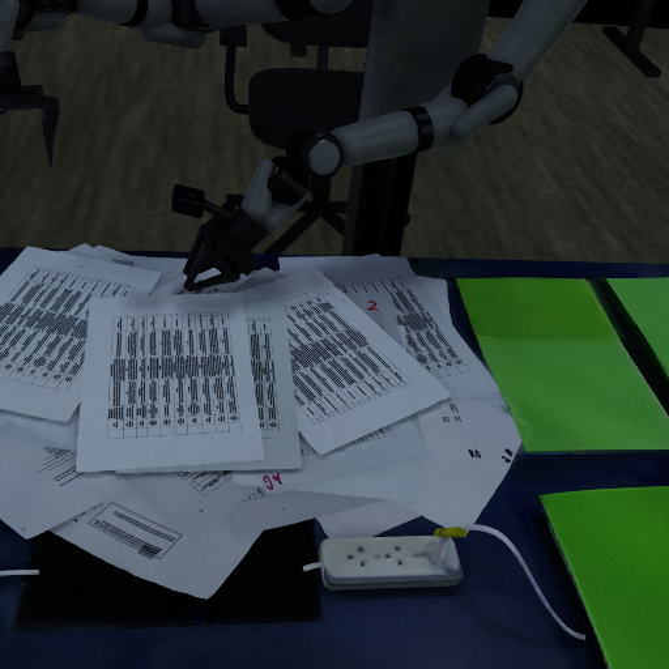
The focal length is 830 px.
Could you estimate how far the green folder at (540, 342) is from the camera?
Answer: 1218 mm
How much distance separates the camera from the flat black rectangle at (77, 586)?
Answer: 836 mm
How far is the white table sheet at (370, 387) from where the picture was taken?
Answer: 1097 mm
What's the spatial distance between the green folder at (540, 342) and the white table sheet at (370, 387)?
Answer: 288 mm
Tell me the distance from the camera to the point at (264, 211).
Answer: 1123 mm
